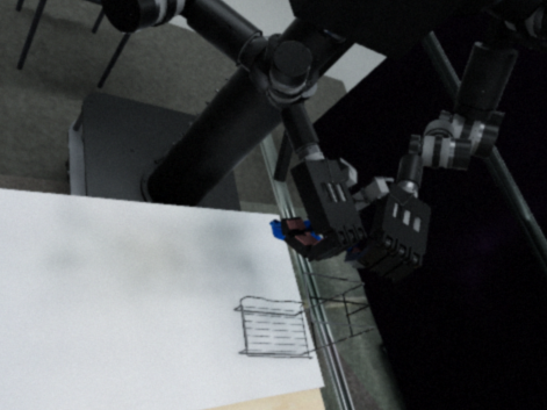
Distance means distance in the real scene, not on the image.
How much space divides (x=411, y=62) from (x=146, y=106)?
1338 millimetres

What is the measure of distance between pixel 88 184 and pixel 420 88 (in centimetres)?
159.0

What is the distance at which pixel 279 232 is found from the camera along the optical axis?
1.126 m

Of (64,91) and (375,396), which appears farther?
(375,396)

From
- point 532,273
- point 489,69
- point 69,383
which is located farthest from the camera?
point 532,273

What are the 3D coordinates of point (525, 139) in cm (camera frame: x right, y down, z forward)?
(97.0, -25.1, 194.5)

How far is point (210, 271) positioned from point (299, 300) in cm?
28.1

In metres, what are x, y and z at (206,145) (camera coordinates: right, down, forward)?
(-0.174, -0.153, 1.271)

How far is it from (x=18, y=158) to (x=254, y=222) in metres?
0.942

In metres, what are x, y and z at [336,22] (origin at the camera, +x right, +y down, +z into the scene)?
(0.118, -0.345, 0.940)

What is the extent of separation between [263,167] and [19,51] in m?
1.193

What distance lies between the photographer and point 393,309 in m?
2.365

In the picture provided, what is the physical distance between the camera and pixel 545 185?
1.891m

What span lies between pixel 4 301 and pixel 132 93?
1.465 metres

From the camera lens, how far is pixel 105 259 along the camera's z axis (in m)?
1.081

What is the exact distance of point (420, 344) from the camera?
2.255m

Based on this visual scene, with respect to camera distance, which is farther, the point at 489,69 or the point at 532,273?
the point at 532,273

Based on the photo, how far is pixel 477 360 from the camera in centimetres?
204.2

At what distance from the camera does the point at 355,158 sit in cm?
259.5

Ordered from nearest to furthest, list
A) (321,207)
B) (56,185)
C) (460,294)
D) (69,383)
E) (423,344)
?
(321,207) < (69,383) < (56,185) < (460,294) < (423,344)

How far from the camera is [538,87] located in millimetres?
1903

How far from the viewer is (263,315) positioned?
4.037ft

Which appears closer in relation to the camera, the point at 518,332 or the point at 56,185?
the point at 56,185
